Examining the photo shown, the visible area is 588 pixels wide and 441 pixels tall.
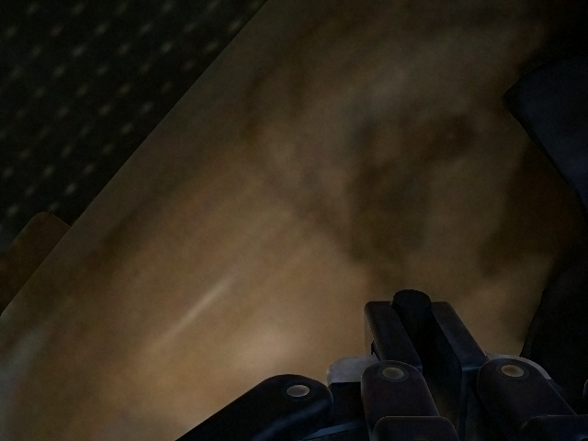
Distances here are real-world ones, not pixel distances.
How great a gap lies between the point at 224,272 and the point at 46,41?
42.9 centimetres

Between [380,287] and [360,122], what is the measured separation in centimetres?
4.9

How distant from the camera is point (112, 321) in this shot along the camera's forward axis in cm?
20.1

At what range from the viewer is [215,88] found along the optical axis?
248 millimetres

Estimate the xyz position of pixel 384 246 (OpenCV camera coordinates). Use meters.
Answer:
(0.026, 0.007, 0.187)

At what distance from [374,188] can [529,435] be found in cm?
9.1

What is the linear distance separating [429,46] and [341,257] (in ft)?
0.204

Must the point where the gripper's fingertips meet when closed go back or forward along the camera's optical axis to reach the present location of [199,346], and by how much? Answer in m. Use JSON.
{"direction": "forward", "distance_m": 0.027}

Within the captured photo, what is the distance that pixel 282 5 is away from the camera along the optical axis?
0.851 feet

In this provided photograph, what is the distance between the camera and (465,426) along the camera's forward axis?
134 millimetres

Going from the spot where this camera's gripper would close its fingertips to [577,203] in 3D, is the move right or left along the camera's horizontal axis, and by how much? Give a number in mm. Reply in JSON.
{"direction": "right", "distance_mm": 52}

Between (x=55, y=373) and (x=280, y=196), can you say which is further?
(x=55, y=373)

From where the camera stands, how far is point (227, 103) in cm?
20.6

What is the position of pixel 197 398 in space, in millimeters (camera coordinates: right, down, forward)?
(-30, 55, 204)

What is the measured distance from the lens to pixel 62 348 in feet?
0.684

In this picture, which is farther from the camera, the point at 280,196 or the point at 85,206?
the point at 85,206

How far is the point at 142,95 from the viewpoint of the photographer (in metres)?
0.566

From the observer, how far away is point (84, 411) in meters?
0.206

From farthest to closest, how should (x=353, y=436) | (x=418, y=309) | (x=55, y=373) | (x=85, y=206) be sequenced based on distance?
(x=85, y=206) → (x=55, y=373) → (x=418, y=309) → (x=353, y=436)

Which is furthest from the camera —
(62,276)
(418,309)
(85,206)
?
(85,206)

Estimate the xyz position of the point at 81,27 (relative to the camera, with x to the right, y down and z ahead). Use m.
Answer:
(-0.175, -0.159, 0.539)

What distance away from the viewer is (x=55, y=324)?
0.213m

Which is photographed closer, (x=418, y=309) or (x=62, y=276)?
(x=418, y=309)

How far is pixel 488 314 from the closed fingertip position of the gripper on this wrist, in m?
0.044

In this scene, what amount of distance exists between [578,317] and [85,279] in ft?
0.479

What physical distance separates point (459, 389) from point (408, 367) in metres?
0.016

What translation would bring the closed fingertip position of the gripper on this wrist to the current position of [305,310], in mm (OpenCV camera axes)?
(-26, -3, 24)
